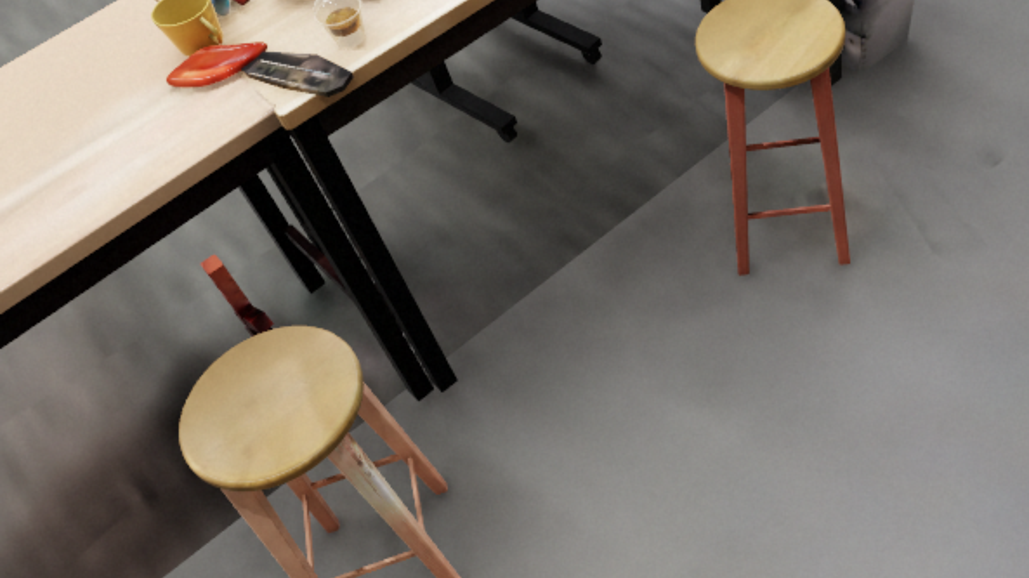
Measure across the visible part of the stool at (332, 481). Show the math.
Physical size ≈ 38.1 cm
Edge pixels: (256, 535), (404, 431)
Size in the image = √((404 − 256)² + (535 − 431)²) = 181 px
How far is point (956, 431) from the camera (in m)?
2.441
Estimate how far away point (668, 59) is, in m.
3.434
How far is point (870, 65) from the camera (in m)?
3.257
